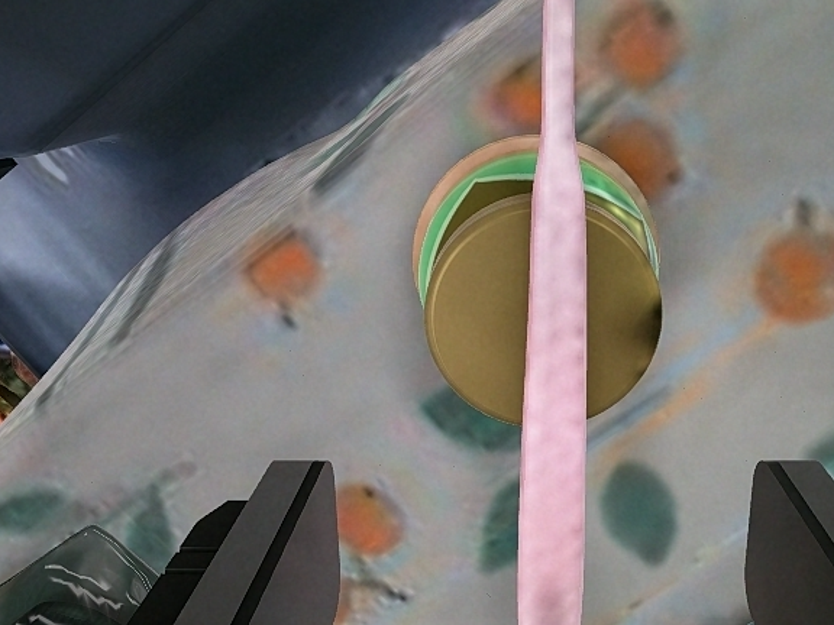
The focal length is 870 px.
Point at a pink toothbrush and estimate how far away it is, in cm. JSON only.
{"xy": [542, 418], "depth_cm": 16.8}
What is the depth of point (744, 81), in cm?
20.9
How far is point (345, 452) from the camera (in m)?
0.239
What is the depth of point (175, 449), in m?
0.238
